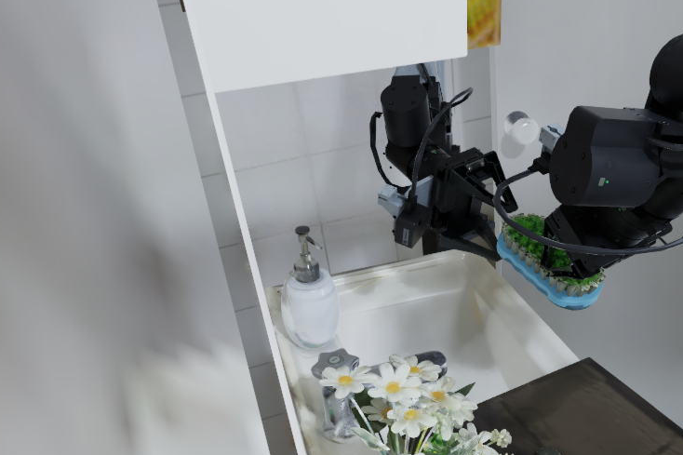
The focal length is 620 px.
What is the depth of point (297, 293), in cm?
75.1
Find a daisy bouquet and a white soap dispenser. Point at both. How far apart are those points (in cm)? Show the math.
Daisy bouquet: at (419, 415), depth ≈ 48.4 cm
White soap dispenser: at (308, 299), depth ≈ 75.0 cm
Offset across the image ≈ 13.8 cm
Depth offset = 75.0 - 48.4 = 26.6 cm
Distance = √(offset across the image² + depth offset²) = √(13.8² + 26.6²) = 30.0 cm
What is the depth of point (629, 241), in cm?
54.3
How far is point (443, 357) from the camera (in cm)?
68.2
